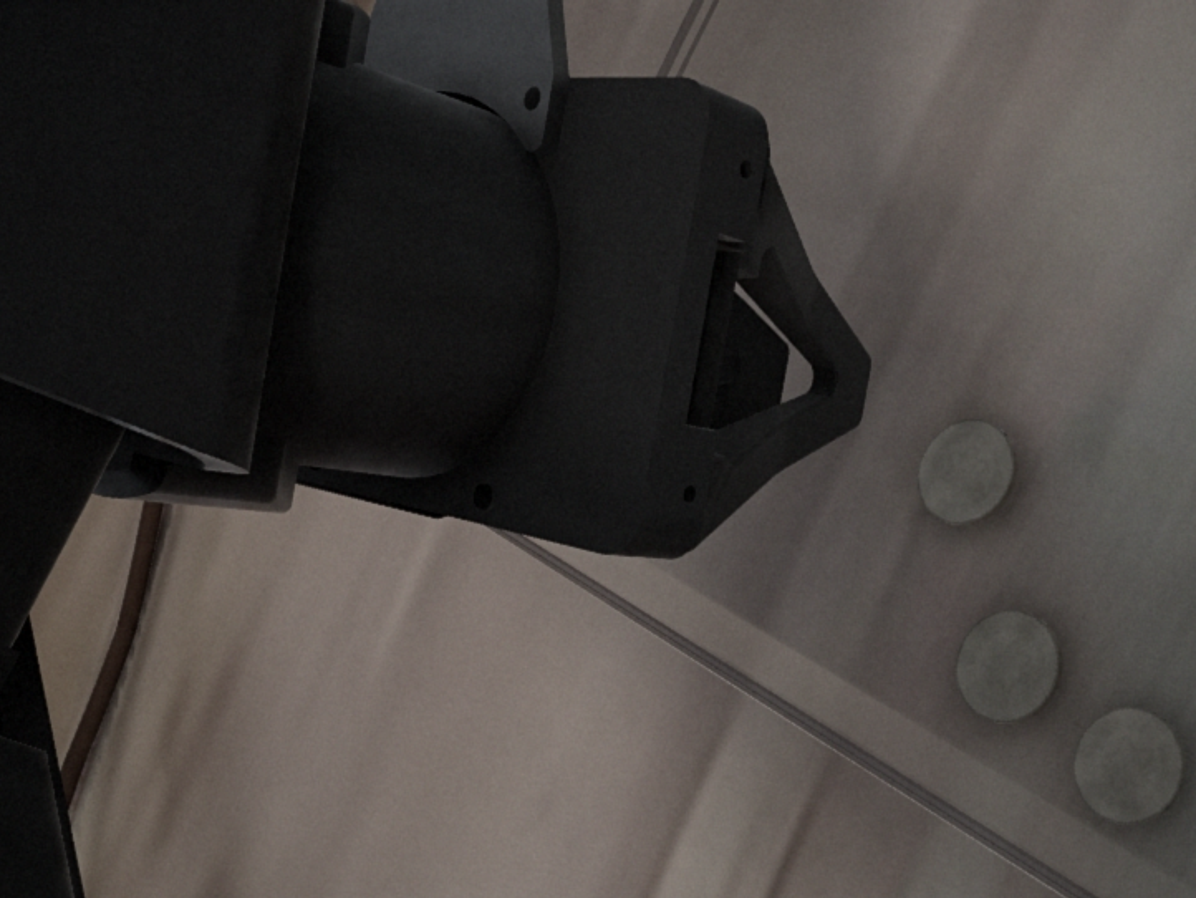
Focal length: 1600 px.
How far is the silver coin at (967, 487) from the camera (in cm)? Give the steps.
Physical size: about 2.5 cm
Edges: (967, 419), (967, 525)
Apparent size = 525 - 419 = 106 px
Depth = focal length * physical size / apparent size = 1600 * 2.5 / 106 = 37.7 cm
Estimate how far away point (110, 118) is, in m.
0.162
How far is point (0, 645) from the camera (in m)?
0.170
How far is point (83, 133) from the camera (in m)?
0.160
